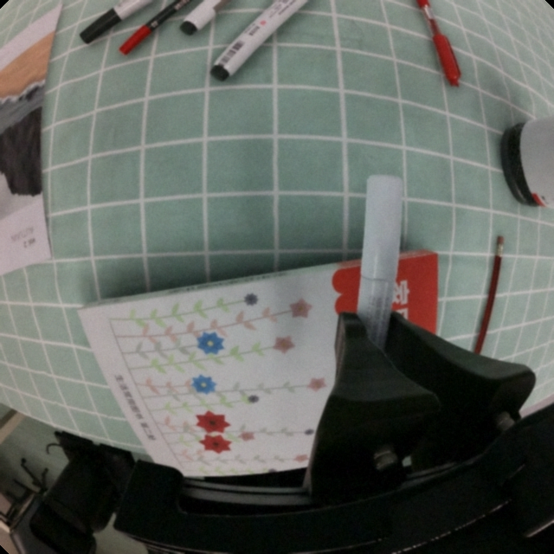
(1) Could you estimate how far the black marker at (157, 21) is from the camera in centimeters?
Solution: 12.1 cm
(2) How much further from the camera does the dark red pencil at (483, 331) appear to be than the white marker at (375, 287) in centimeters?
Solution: 10.0 cm
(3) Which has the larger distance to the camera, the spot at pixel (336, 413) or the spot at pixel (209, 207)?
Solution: the spot at pixel (209, 207)
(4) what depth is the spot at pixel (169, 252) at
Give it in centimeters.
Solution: 17.4 cm
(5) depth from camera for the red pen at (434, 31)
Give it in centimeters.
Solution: 12.9 cm
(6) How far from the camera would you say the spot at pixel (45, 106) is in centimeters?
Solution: 13.5 cm
